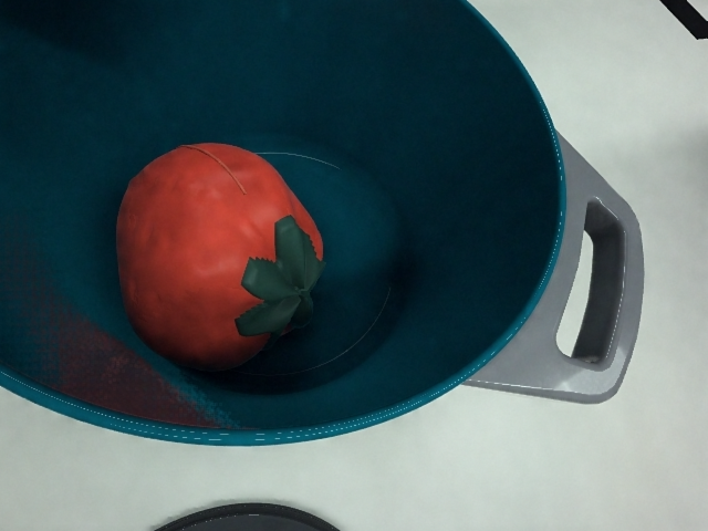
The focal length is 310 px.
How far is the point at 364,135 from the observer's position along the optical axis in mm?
127

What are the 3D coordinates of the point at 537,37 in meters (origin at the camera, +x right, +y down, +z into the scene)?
(0.138, -0.172, 0.237)

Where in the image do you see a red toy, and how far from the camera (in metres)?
(183, 215), 0.070 metres

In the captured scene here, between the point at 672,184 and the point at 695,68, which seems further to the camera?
the point at 695,68

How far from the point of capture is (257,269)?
72mm

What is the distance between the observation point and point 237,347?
83mm

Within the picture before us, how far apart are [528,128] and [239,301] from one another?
79 mm

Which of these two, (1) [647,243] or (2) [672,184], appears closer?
(1) [647,243]

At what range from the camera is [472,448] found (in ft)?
0.40

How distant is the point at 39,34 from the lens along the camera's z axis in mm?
64

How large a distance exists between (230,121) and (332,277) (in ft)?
0.24

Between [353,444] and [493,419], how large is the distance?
0.06m

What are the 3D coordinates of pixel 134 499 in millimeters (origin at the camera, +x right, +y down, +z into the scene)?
(-65, 69, 93)

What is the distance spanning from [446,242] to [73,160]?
0.11 metres

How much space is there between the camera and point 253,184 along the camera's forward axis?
75 mm

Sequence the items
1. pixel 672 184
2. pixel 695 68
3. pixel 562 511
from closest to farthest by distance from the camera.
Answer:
pixel 562 511 → pixel 672 184 → pixel 695 68

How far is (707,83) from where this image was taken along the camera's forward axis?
0.28 meters

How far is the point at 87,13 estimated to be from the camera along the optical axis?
71mm
